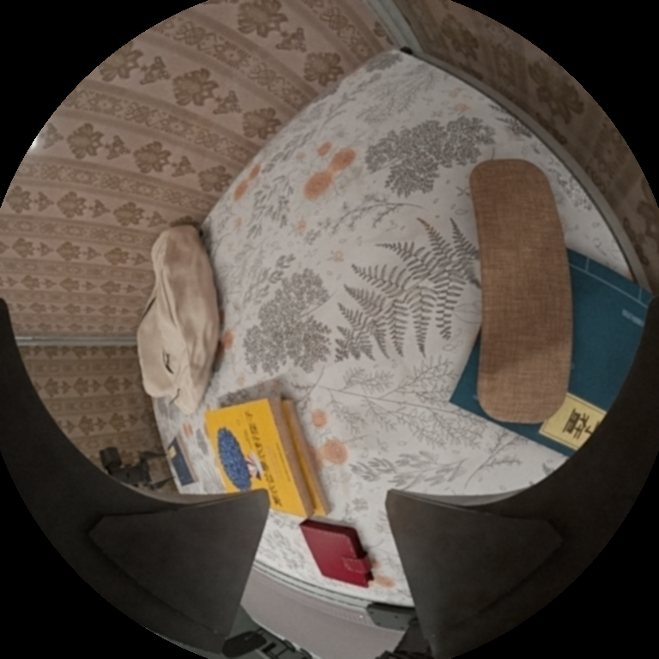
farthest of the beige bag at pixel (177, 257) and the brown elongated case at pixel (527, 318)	the beige bag
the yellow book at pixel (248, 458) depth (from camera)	26 centimeters
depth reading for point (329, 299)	23 centimeters
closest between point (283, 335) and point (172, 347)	point (283, 335)
